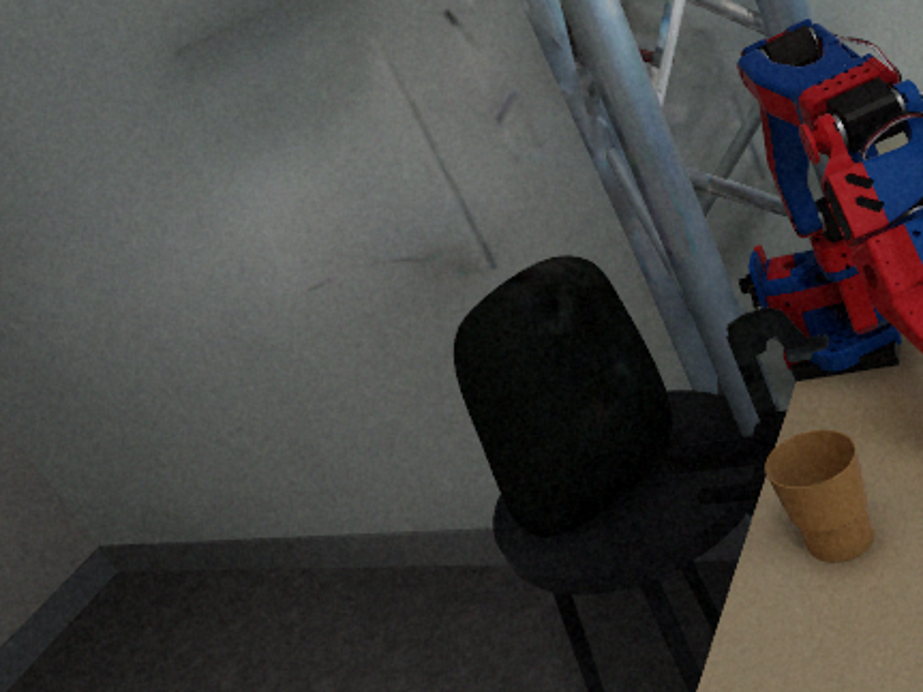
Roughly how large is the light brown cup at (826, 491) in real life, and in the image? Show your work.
Physical size ≈ 8.0 cm
Opposite edges: (798, 435), (858, 555)
Apparent size = sqrt((858 - 798)^2 + (555 - 435)^2) = 134 px
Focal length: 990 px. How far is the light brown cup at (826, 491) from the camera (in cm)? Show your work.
Distance from the camera = focal length * physical size / apparent size = 990 * 8.0 / 134 = 59.1 cm
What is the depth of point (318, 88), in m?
1.536
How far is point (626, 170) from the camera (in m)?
1.240
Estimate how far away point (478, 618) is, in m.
1.920
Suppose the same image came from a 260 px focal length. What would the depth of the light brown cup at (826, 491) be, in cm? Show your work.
Distance from the camera = focal length * physical size / apparent size = 260 * 8.0 / 134 = 15.5 cm
